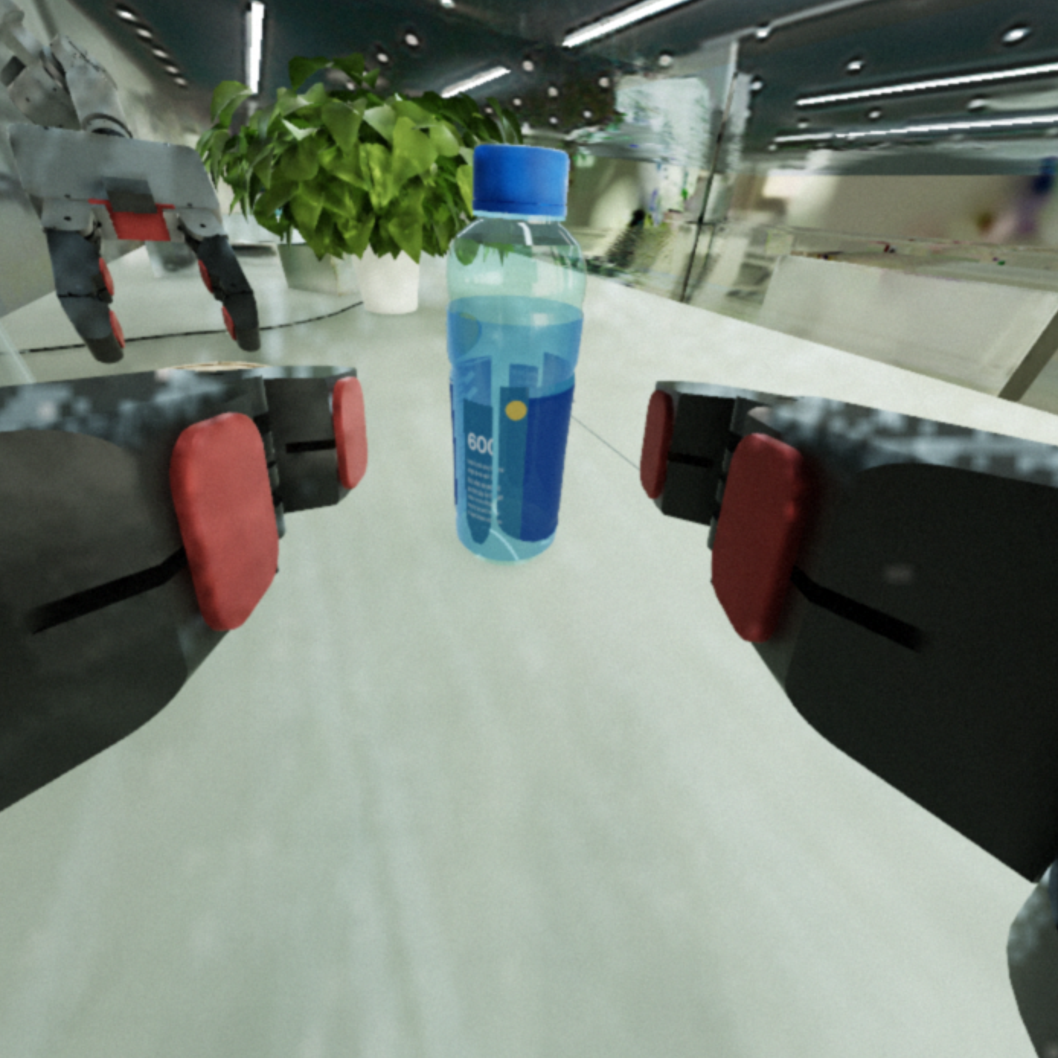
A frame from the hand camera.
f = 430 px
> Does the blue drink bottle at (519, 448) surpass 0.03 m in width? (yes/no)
Yes.
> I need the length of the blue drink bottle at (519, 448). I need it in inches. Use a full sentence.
The physical length of the blue drink bottle at (519, 448) comes to roughly 7.0 in.
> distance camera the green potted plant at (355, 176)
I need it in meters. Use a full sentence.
Looking through the camera, the green potted plant at (355, 176) is about 0.549 m away.
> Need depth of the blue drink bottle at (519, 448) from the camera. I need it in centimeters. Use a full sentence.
Looking through the camera, the blue drink bottle at (519, 448) is about 21.9 cm away.
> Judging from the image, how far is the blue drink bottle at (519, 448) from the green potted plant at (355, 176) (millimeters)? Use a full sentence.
The vector from the blue drink bottle at (519, 448) to the green potted plant at (355, 176) has a length of 546 mm.
